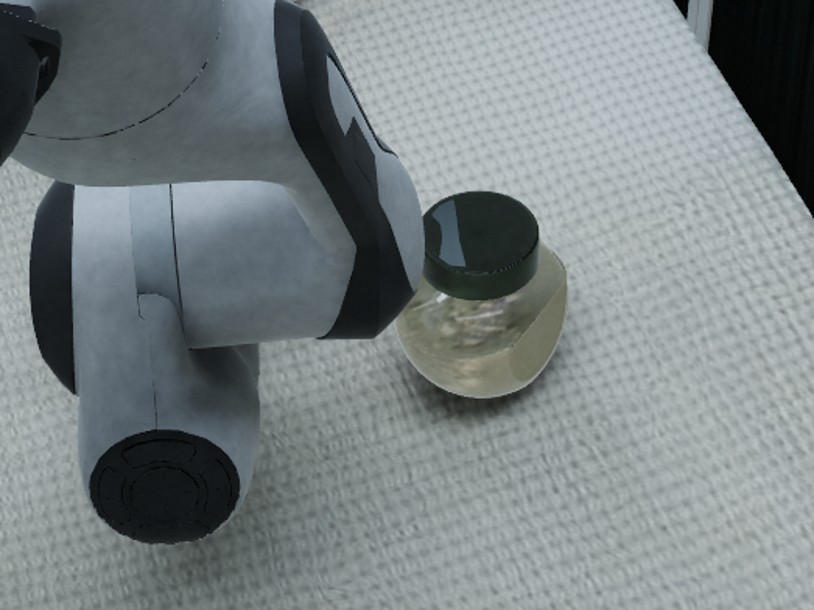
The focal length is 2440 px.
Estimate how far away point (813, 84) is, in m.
2.076
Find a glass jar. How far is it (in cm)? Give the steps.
Position in the image: (509, 344)
Edge pixels: (405, 353), (569, 303)
Apparent span = sqrt((569 - 405)^2 + (353 - 303)^2) = 171 px
True span ≈ 9.3 cm
Depth = focal length * true span / apparent span = 2440 * 9.3 / 171 = 132.7 cm
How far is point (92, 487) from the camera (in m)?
1.119
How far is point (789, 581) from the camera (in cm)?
123.0
